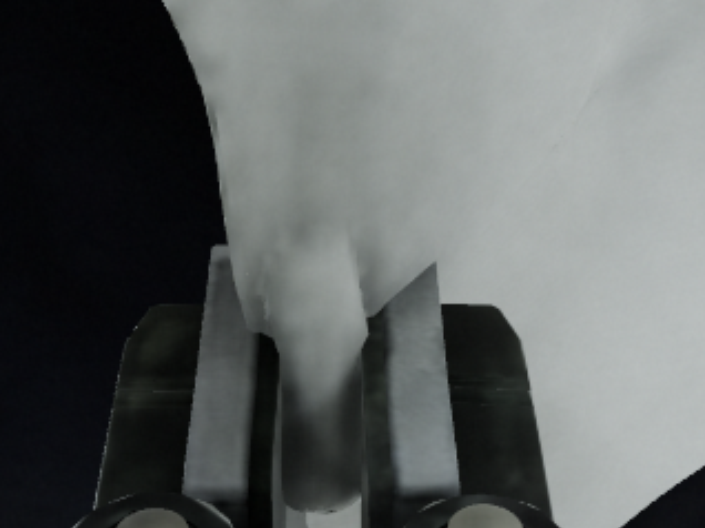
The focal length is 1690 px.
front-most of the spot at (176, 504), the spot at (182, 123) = the spot at (176, 504)
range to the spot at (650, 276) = 202 mm
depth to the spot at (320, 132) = 132 mm
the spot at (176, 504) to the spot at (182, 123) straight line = 130 mm
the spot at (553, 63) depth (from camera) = 149 mm
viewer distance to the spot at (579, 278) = 194 mm
